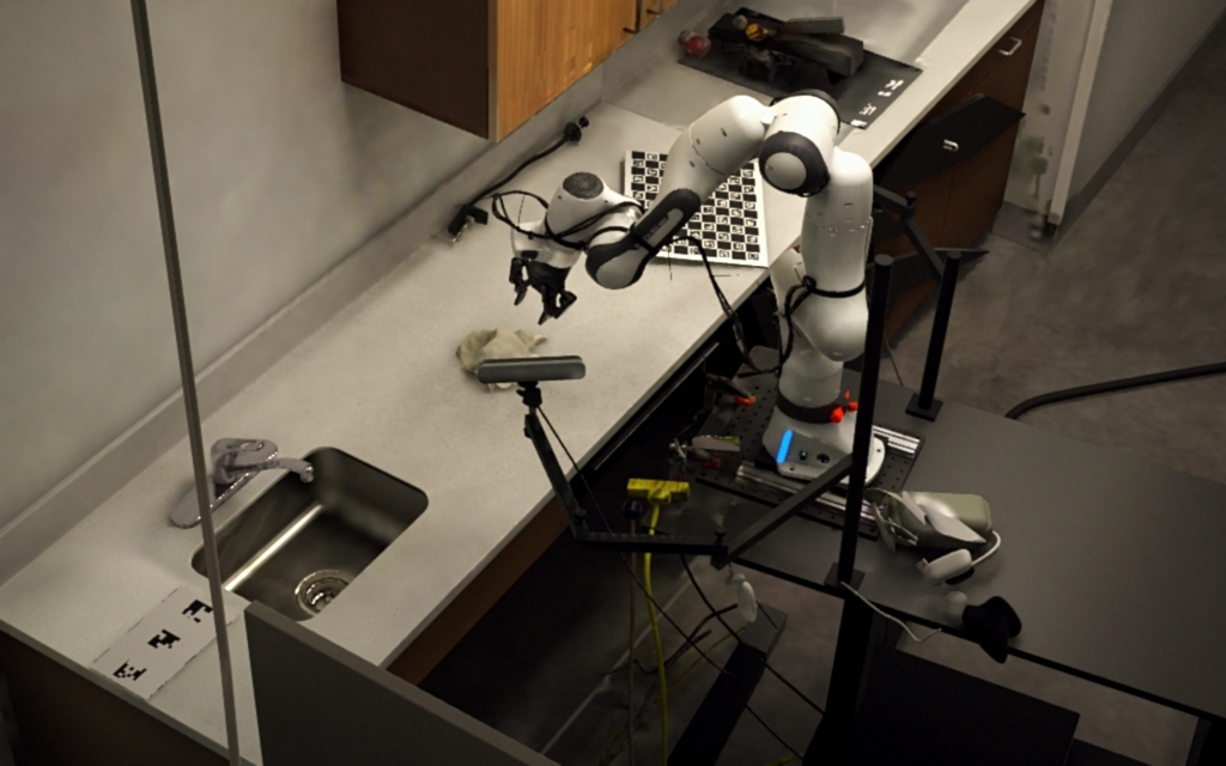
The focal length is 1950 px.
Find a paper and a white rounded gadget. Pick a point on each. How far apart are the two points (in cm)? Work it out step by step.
Paper: at (156, 648), depth ~ 316.3 cm
White rounded gadget: at (950, 565), depth ~ 331.0 cm
Difference in the image plane ~ 131.9 cm
Depth difference = 331.0 - 316.3 = 14.7 cm
Distance = sqrt(difference in the image plane**2 + depth difference**2) = sqrt(131.9**2 + 14.7**2) = 132.7 cm
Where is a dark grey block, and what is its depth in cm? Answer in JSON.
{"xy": [760, 35], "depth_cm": 447.6}
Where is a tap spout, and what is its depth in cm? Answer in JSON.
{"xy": [234, 468], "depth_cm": 340.6}
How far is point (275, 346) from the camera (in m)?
3.691
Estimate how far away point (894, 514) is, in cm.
347.5
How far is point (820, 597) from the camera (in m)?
4.495
